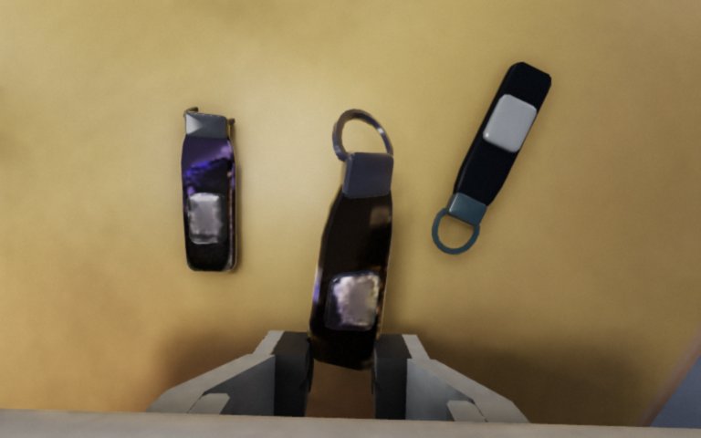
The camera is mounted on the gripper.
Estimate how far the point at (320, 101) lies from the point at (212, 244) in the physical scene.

8.0 cm

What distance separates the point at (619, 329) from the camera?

11.5 cm

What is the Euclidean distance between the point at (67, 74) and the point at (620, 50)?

25.3 cm

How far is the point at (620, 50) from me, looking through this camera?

11.3 cm

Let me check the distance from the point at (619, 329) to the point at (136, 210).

23.0 cm

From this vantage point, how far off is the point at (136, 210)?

11.5 cm

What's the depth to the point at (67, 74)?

11.5 cm

